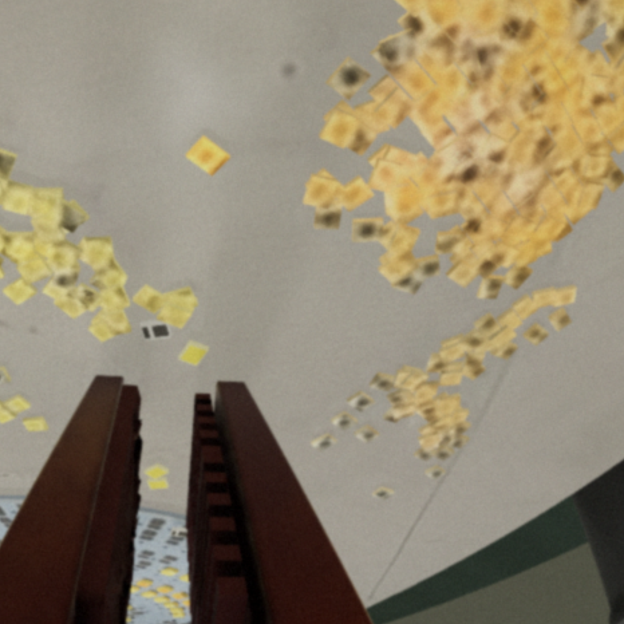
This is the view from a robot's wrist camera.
Depth estimate for the spot at pixel (439, 201), please. I need it in centimetres. A rough figure will do. Say it as you would aloud.
six centimetres
Depth estimate for the spot at pixel (530, 226), please. I need it in centimetres. A rough figure will do. Say it as you would aloud.
seven centimetres
Depth estimate for the spot at pixel (212, 422), please. I need it in centimetres. A rough figure will do. Say it as you would aloud.
six centimetres
